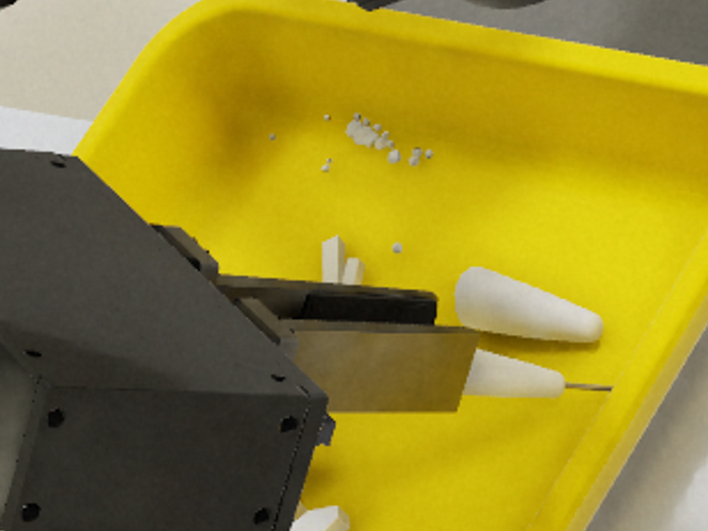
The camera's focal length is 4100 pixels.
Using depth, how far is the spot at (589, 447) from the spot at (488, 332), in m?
0.11
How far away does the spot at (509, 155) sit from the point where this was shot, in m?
1.28
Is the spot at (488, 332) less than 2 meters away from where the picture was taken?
yes
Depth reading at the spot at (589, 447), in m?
1.13
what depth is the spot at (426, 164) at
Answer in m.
1.30
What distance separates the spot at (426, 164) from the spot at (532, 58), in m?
0.07
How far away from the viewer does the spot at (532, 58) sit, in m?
1.25
